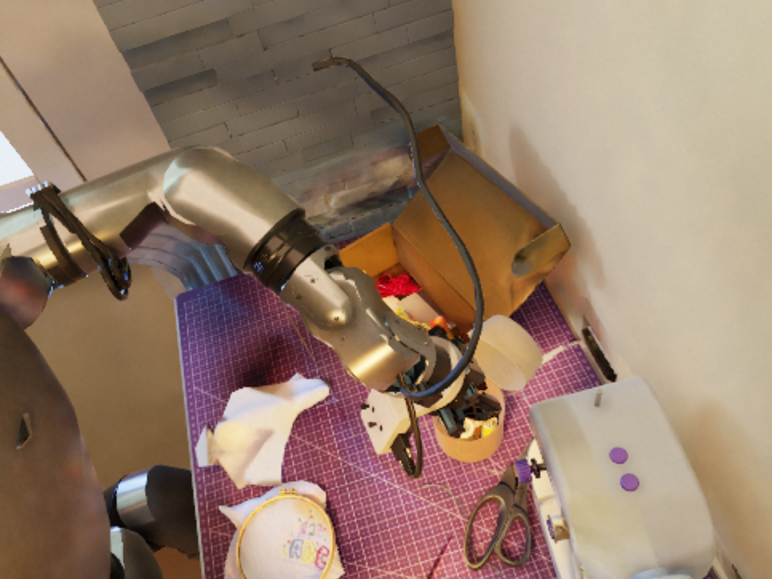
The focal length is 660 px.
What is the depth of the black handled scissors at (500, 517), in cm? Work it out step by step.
Physical span: about 5.5 cm
Edge pixels: (468, 517), (527, 517)
Apparent span = 527 - 468 = 59 px
Depth = focal length * physical span / apparent span = 660 * 5.5 / 59 = 61.5 cm
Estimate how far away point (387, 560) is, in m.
0.637
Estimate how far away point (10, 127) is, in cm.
79.6
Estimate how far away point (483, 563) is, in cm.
60.4
